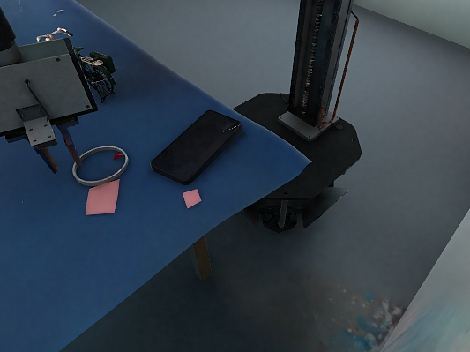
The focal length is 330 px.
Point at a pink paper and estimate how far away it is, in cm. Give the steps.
Position in the image: (103, 203)
Edges: (88, 195), (117, 198)
Apparent size = sqrt((117 - 88)**2 + (198 - 195)**2) = 29 px
True size ~ 4.4 cm
Distance = focal length * true size / apparent size = 330 * 4.4 / 29 = 50.1 cm
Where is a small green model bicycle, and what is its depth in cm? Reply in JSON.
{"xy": [82, 61], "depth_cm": 60.8}
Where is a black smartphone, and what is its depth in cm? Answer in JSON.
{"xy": [194, 151], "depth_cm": 54.4}
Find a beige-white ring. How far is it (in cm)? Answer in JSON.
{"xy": [107, 147], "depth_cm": 55.5}
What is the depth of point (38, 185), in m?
0.50
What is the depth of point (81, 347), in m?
1.04
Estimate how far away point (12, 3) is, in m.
0.91
